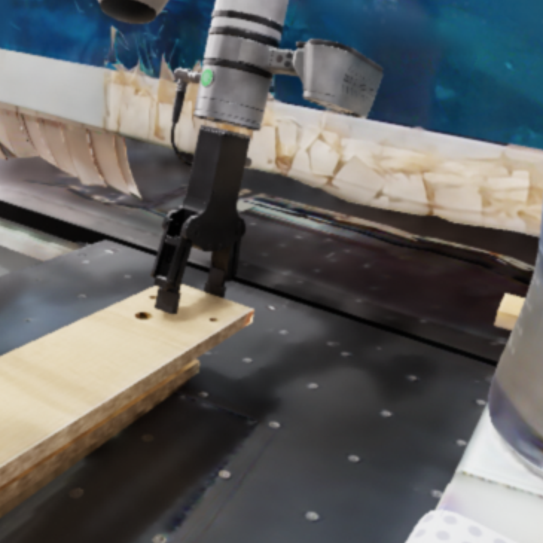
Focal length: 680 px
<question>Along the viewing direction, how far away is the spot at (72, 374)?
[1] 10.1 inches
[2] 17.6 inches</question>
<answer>2</answer>
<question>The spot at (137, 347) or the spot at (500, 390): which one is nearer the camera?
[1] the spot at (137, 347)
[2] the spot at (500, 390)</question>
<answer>2</answer>
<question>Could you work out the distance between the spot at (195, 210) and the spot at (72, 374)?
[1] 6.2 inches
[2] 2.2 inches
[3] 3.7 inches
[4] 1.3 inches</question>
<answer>1</answer>
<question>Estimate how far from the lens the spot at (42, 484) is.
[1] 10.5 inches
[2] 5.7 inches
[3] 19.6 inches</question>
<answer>3</answer>
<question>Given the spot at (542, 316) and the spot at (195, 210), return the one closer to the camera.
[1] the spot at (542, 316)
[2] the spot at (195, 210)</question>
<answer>1</answer>
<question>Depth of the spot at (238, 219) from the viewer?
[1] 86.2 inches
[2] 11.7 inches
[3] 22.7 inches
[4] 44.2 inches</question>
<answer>3</answer>
